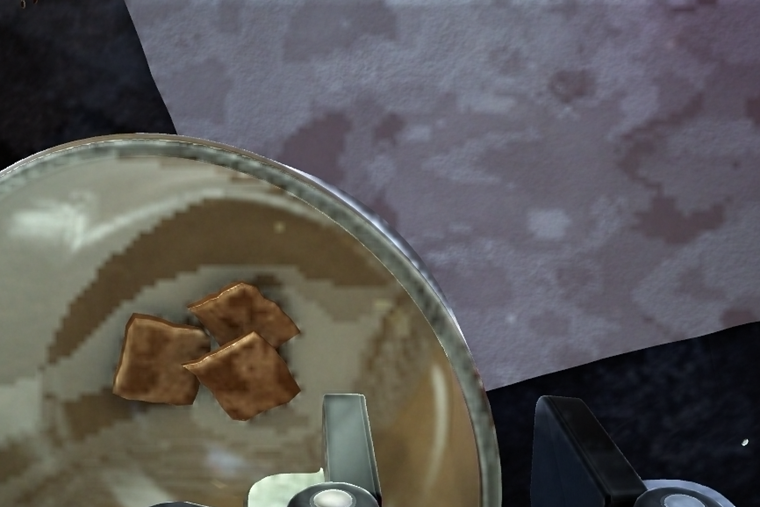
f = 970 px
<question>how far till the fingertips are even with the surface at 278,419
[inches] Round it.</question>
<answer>Approximately 2 in.</answer>
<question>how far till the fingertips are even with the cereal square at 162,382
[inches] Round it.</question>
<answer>Approximately 2 in.</answer>
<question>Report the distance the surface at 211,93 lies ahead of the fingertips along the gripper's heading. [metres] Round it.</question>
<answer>Approximately 0.06 m.</answer>
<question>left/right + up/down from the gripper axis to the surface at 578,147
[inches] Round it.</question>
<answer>1 in right, 2 in up.</answer>
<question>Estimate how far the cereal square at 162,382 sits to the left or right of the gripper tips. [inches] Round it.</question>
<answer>2 in left.</answer>
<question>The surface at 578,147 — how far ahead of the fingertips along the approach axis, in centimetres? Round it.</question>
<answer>Approximately 4 cm.</answer>
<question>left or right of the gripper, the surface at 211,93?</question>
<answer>Left.</answer>
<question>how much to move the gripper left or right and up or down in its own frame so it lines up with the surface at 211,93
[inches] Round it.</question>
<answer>2 in left, 2 in up.</answer>
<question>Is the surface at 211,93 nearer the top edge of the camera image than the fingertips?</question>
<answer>Yes.</answer>
